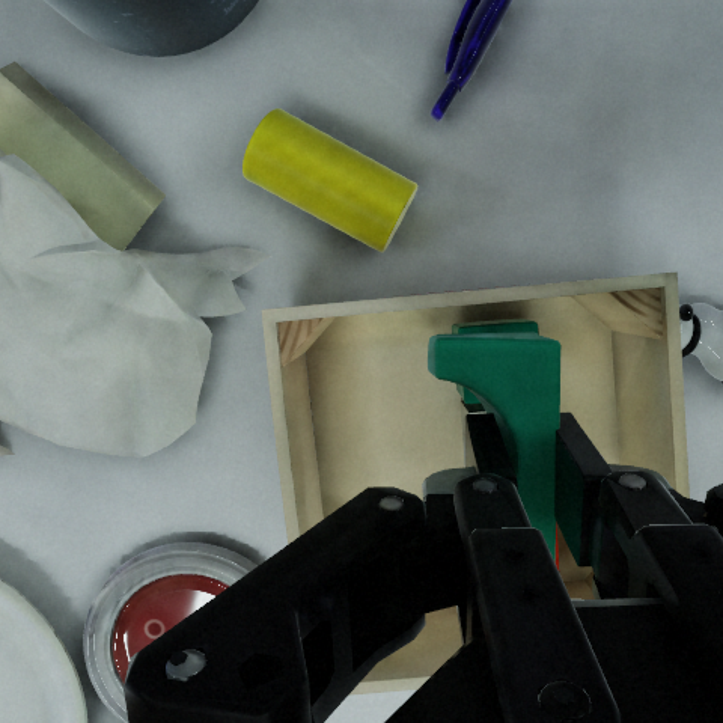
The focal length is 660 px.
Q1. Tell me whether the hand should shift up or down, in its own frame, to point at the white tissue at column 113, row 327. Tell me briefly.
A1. The gripper should go up.

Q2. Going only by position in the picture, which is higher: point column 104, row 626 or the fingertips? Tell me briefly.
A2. In the picture, the fingertips appear higher than point column 104, row 626.

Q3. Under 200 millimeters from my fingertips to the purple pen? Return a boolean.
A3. True

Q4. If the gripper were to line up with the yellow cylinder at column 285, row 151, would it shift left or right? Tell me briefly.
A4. Left, no doubt.

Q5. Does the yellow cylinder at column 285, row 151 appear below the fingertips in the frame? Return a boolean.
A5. False.

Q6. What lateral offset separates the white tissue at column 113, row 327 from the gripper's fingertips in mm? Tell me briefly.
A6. For the white tissue at column 113, row 327: 135 millimeters left.

